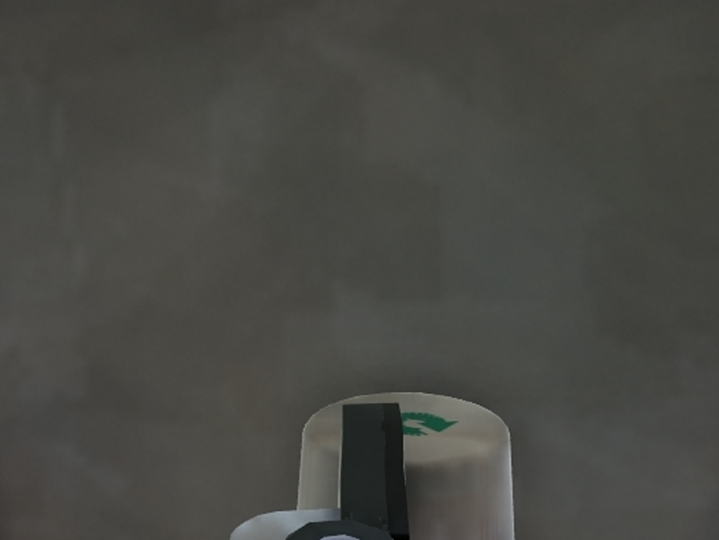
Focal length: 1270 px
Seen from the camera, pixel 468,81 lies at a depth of 20.8cm.
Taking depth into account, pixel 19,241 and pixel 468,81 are 8.0cm apart.
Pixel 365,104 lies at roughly 21.0cm from the camera.
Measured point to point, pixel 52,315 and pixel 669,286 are 10.6cm apart.
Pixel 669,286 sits 21.7cm from the camera.
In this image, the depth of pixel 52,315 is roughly 21.9cm.
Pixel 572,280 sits 21.7cm from the camera.
